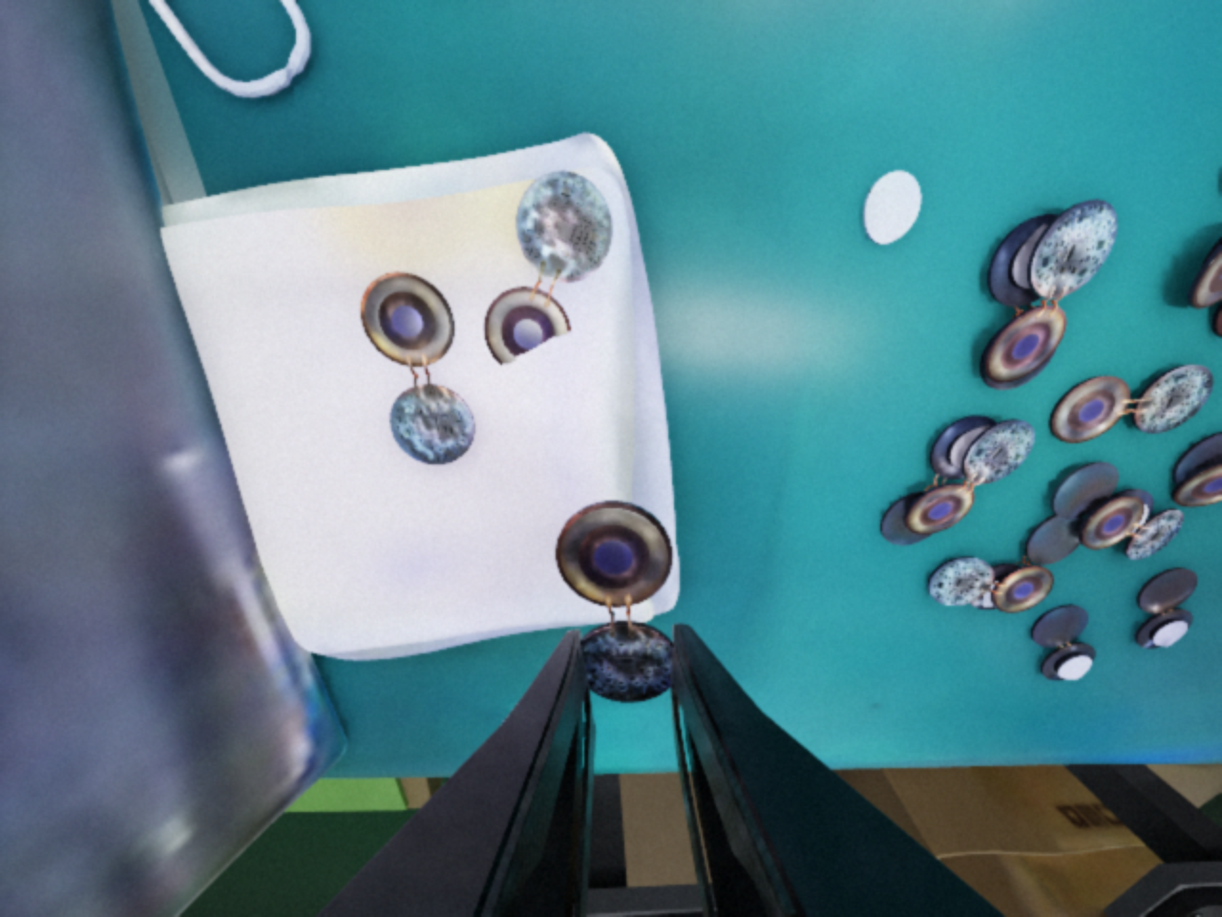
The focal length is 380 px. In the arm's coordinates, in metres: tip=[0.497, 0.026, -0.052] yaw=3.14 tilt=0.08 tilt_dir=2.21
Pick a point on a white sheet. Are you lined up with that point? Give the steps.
White sheet: at (407, 556)
Going straight down, the gripper lands at: (614, 550)
Error right in the image ~ -0.074 m
Error up in the image ~ 0.000 m
Image right, in the arm's axes = (cos(yaw), sin(yaw)) = (cos(3.14), sin(3.14)) = (-1.000, 0.002)
Image up, in the arm's axes = (-sin(yaw), cos(yaw)) = (-0.002, -1.000)
Move = error right * image right + error up * image up = -0.074 * (-1.000, 0.002) + 0.000 * (-0.002, -1.000) = (0.074, 0.000) m
Target = tip + move = (0.497, 0.026) + (0.074, 0.000) = (0.571, 0.026) m
Distance to move = sqrt(0.074**2 + 0.000**2) = 0.074 m
Lined up (within 0.02 m)? 0.074 >= 0.02, so no
